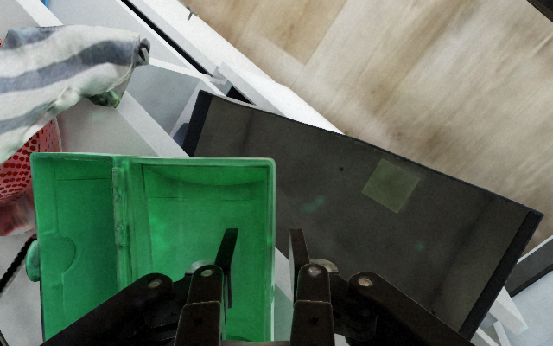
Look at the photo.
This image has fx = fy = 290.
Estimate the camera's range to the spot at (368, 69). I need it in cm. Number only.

71.5

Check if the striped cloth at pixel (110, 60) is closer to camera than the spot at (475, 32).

Yes

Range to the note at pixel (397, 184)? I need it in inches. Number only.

13.2

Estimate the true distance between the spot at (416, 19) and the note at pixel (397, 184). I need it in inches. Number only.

20.2

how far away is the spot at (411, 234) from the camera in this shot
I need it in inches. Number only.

13.1

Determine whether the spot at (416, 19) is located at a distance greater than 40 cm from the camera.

Yes

